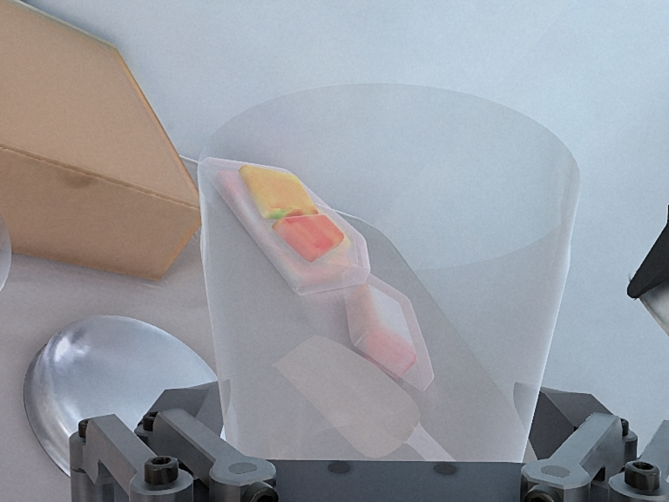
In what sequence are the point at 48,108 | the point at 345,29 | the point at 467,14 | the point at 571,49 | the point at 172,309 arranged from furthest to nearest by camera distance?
the point at 571,49 > the point at 467,14 > the point at 345,29 > the point at 172,309 > the point at 48,108

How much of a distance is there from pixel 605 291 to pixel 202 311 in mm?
340

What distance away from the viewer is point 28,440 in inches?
10.65

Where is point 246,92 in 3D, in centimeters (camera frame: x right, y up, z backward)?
(-6.6, 12.0, -55.4)

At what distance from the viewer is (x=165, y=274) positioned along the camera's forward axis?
1.356 ft

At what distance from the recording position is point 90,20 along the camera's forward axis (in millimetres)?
455

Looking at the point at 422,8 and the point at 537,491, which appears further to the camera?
the point at 422,8

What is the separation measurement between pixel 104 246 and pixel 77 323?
6.2 cm

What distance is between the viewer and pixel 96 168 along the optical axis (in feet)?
1.097

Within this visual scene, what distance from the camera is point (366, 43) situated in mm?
575

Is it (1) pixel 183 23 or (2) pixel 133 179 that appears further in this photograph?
(1) pixel 183 23

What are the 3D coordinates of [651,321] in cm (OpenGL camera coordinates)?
(24.2, -5.4, -55.9)

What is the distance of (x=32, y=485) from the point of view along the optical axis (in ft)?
0.846

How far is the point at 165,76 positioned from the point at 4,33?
0.467 ft

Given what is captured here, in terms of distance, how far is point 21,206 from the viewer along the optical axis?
32.6 cm

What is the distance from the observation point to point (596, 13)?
63.6 cm

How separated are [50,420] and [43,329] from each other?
0.191 feet
